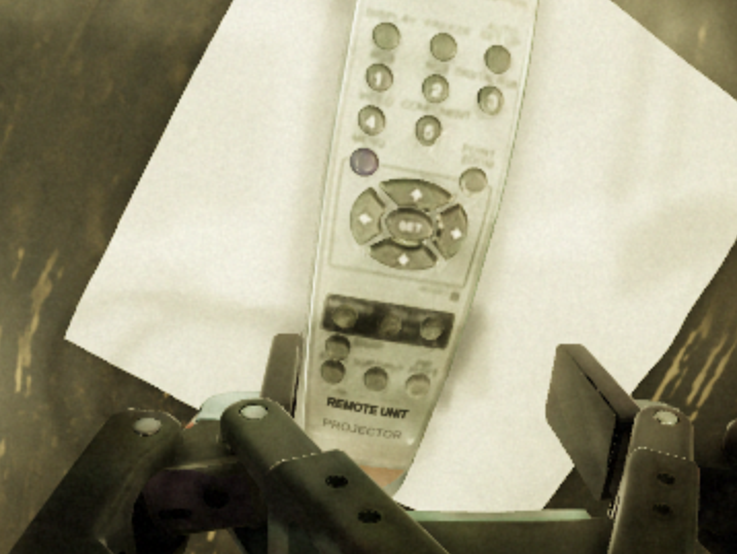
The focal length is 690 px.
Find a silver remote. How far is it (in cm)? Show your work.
Position in the image: (381, 167)
Edges: (321, 187), (496, 219)
Size in the image = √((496 − 321)² + (219 − 187)²) = 178 px
Actual size ≈ 4.6 cm
Depth = focal length × actual size ÷ size in the image = 690 × 4.6 ÷ 178 = 17.8 cm
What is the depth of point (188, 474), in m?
0.114
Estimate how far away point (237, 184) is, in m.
0.183
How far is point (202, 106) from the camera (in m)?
0.175
